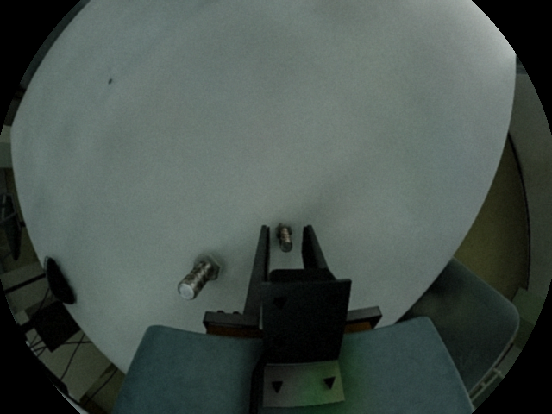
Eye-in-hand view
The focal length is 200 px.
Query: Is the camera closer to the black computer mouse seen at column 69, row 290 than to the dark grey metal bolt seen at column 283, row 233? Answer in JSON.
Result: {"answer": false}
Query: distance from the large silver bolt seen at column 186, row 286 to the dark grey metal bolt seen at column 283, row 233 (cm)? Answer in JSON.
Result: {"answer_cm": 9.7}
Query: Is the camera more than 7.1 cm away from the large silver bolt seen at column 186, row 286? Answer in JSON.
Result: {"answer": true}
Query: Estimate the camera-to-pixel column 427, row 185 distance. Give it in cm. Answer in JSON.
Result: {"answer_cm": 20.3}
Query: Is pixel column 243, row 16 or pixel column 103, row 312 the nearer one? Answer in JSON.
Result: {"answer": "pixel column 243, row 16"}
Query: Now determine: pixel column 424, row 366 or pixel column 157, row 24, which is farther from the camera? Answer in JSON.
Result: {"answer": "pixel column 157, row 24"}
